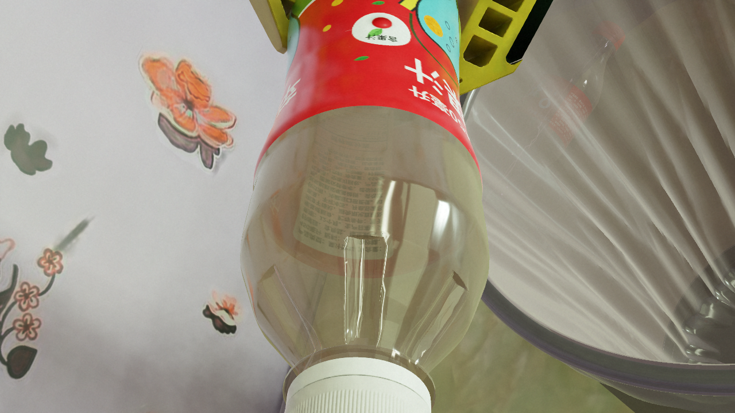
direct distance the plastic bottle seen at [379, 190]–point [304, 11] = 10.6 cm
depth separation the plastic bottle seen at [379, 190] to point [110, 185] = 48.5 cm
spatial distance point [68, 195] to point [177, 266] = 11.9 cm
